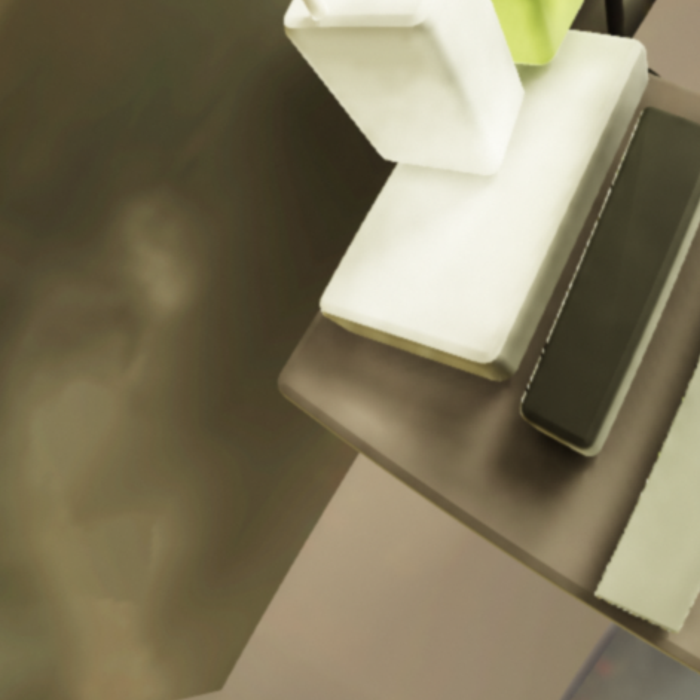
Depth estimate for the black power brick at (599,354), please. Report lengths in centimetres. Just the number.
18.0

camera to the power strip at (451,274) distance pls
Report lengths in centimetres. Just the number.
20.6

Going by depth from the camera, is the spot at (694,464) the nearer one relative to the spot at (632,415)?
yes

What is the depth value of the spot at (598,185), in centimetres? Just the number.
20.9

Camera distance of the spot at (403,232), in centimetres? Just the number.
21.8

